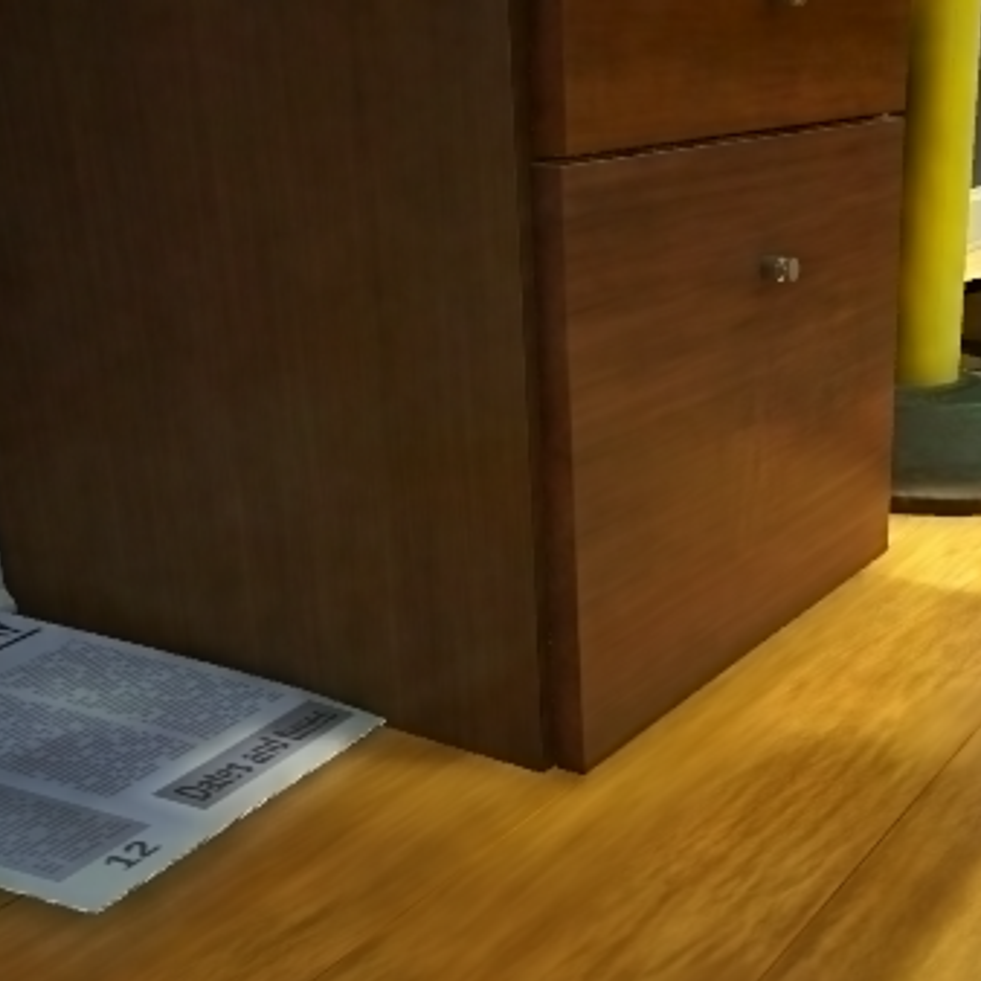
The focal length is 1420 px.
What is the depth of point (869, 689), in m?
0.725
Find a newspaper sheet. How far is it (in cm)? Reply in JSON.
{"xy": [120, 764], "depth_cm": 63.9}
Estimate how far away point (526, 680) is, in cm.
63.6
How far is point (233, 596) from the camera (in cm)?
72.9
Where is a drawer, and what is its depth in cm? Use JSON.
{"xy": [735, 422], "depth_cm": 71.3}
